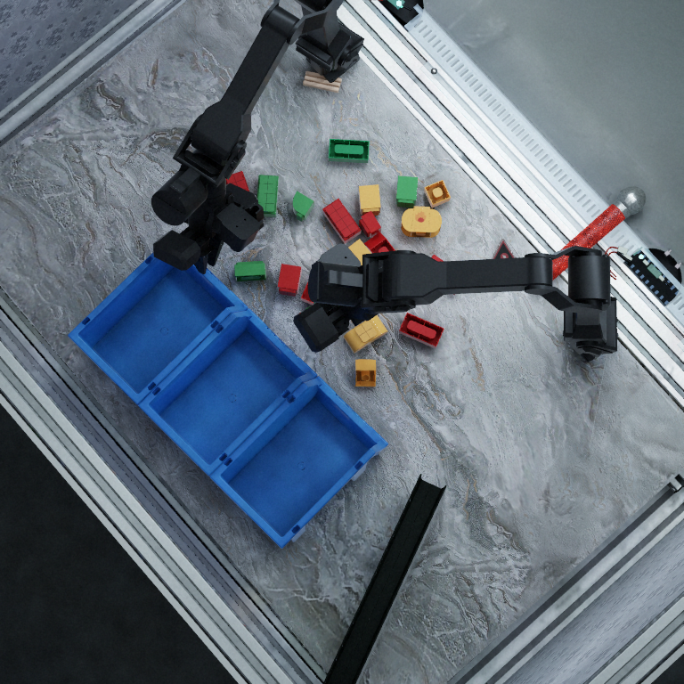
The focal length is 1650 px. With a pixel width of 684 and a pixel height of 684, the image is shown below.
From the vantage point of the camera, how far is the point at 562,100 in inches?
105.50

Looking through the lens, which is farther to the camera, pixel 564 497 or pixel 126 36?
pixel 126 36

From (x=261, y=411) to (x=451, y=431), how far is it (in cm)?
30.0

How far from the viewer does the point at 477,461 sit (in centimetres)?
257.2

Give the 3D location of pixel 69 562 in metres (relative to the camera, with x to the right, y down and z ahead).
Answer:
(-0.548, 0.443, 3.316)

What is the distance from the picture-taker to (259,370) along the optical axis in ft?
8.506

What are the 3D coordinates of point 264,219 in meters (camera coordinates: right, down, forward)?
(-0.123, -0.196, 2.644)

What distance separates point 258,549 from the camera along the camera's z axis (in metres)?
2.546

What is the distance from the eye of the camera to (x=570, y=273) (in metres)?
2.230

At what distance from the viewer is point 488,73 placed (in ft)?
8.819

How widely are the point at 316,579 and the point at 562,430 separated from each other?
1.469 feet

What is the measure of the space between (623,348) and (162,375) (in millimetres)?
727

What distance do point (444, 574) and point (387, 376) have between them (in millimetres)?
321

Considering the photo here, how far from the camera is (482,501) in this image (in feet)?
8.399

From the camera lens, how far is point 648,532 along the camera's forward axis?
2.602 m

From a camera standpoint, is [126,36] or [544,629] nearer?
[544,629]
